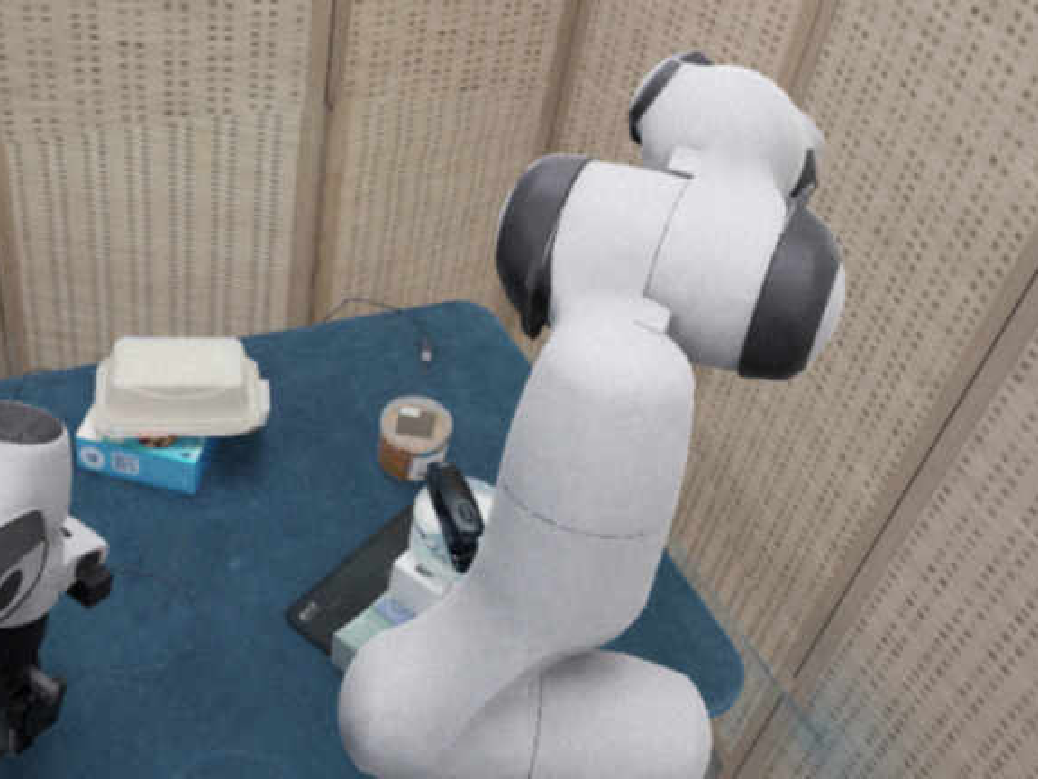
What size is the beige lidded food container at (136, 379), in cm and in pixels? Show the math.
Actual size ≈ 19.4 cm
Edges: (95, 387), (268, 387)
Size in the image = 268 - 95 = 173 px
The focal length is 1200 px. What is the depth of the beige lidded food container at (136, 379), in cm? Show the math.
Distance = focal length × actual size / size in the image = 1200 × 19.4 / 173 = 134.6 cm
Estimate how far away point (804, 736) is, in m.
1.820
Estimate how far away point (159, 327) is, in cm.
206.3
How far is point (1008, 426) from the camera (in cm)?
137.8
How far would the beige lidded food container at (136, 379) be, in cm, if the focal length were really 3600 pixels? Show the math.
Distance = focal length × actual size / size in the image = 3600 × 19.4 / 173 = 403.7 cm
